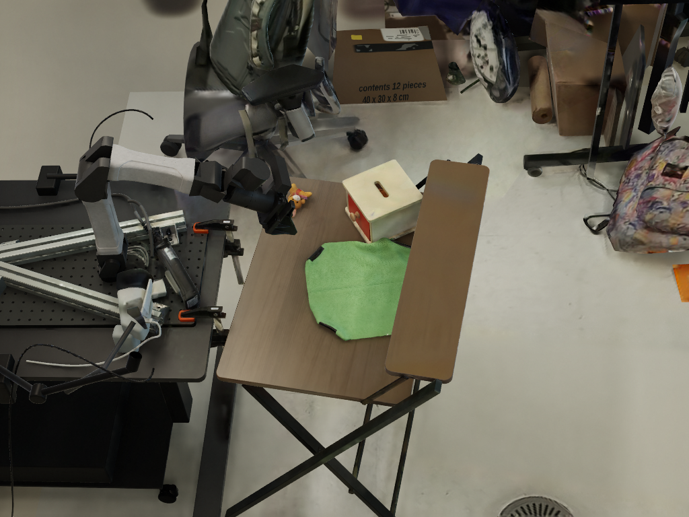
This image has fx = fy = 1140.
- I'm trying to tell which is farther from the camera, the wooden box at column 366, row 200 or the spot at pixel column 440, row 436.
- the spot at pixel column 440, row 436
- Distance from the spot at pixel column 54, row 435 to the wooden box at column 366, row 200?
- 1.11 m
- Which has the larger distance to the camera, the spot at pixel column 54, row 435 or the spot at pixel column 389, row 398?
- the spot at pixel column 54, row 435
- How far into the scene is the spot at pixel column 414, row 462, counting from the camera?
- 3.23 m
